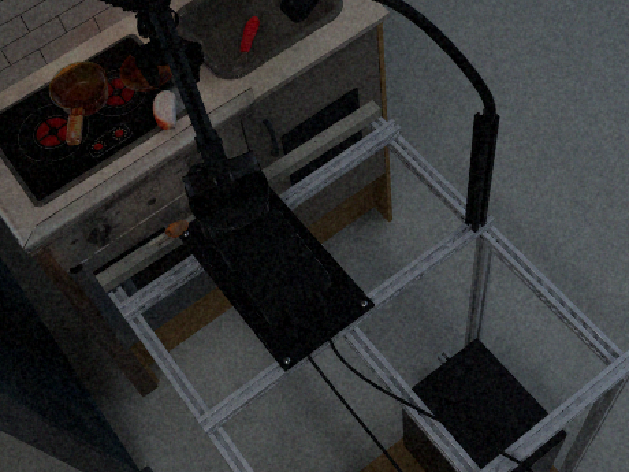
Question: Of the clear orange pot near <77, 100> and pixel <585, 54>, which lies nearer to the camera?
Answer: The clear orange pot near <77, 100>.

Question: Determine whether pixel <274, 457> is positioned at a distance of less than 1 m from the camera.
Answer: no

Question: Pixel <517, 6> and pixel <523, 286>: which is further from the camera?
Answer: Pixel <517, 6> is more distant.

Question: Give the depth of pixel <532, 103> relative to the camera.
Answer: Around 2.07 m.

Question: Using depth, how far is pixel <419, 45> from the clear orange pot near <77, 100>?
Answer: That's roughly 1.06 m.

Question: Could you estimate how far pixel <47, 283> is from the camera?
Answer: The depth is 1.97 m.

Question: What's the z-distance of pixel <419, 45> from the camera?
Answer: Around 2.19 m.

